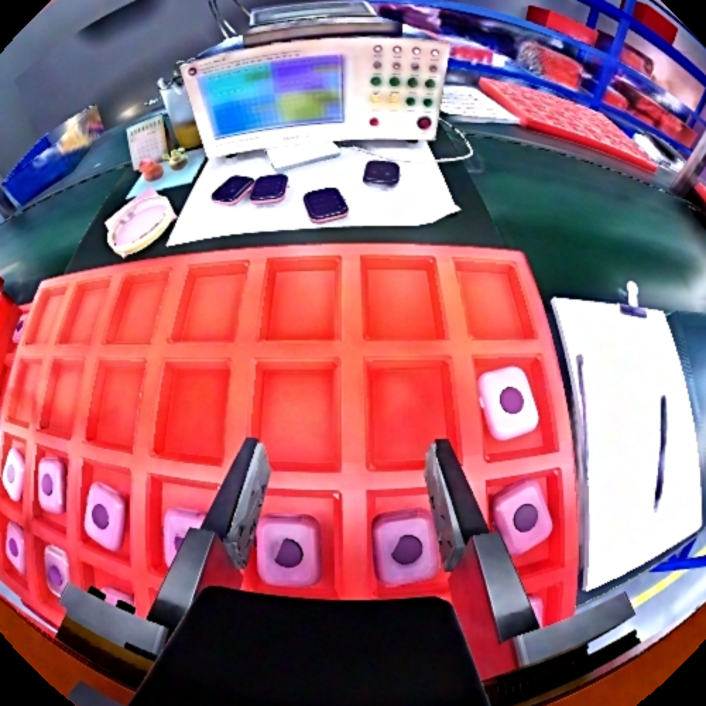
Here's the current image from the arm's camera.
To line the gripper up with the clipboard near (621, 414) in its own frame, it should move 27 cm to the right and 9 cm down.
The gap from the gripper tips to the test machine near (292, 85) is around 35 cm.
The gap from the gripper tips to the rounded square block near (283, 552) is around 10 cm.
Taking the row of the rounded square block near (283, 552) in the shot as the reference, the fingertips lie above it.
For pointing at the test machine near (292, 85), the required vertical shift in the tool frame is up.
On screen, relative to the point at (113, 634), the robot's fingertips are higher.
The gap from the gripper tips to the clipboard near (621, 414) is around 31 cm.
